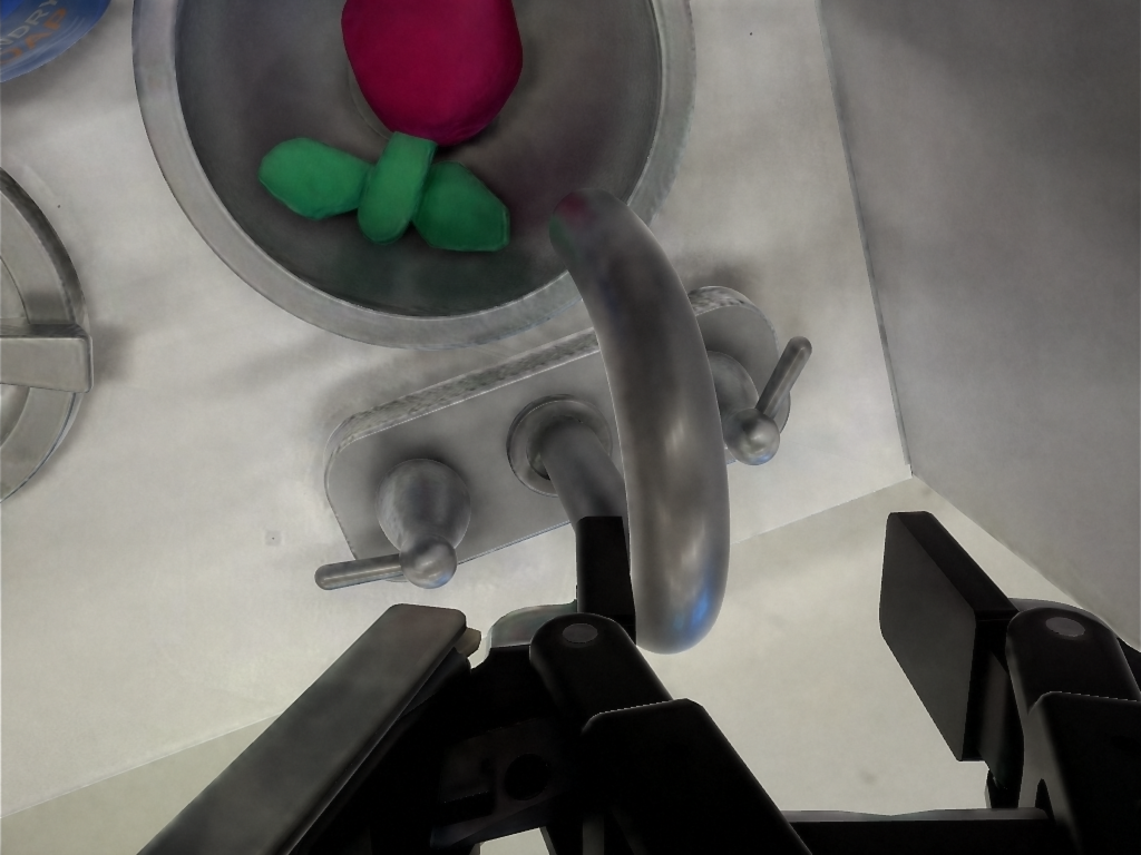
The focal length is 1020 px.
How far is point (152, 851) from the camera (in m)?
0.08
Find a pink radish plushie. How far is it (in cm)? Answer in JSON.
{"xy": [430, 87], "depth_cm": 31.8}
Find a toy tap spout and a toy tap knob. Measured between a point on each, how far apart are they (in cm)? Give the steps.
Toy tap spout: at (669, 371), depth ≈ 18.3 cm
Toy tap knob: at (740, 421), depth ≈ 29.4 cm
Gap in the image plane ≈ 3.2 cm
Depth gap = 29.4 - 18.3 = 11.1 cm
Straight-line distance = √(gap in the image plane² + depth gap²) = √(3.2² + 11.1²) = 11.6 cm
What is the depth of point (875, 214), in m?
0.34
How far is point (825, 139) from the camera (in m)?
0.34
